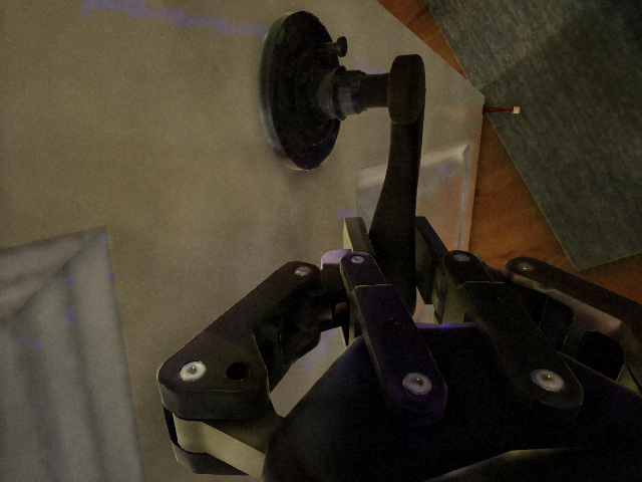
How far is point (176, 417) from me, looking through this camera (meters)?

roughly 0.083 m

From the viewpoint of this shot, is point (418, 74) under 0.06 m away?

no

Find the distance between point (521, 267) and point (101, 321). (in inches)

roughly 4.9 in

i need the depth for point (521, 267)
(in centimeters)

roughly 12.2 cm

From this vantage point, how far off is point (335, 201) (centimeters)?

roughly 22.3 cm

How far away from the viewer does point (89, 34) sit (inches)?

roughly 3.5 in

